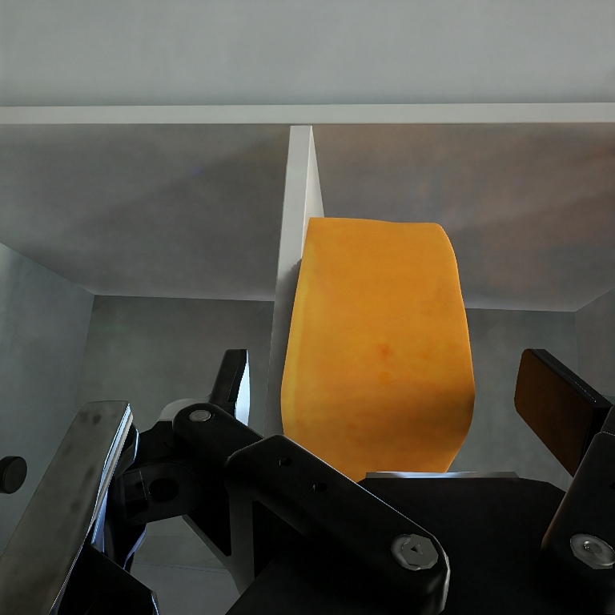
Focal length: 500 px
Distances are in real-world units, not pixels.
Question: Distance from the spot at pixel x=583, y=253 to the spot at pixel x=14, y=385? No need to be exact.
Answer: 42 cm.

Question: If I'm looking through this camera, how far away is the spot at pixel x=260, y=395? No need to be exact.
Answer: 46 cm.

Question: What's the range from the camera to the spot at pixel x=583, y=253? No need to be exact.
Answer: 32 cm.

Question: Calculate the distance from the spot at pixel x=572, y=327 to the spot at pixel x=260, y=395. No need to be exact.
Answer: 29 cm.

Question: Estimate the distance from the camera to the spot at pixel x=146, y=604. No need to be exact.
Answer: 7 cm.

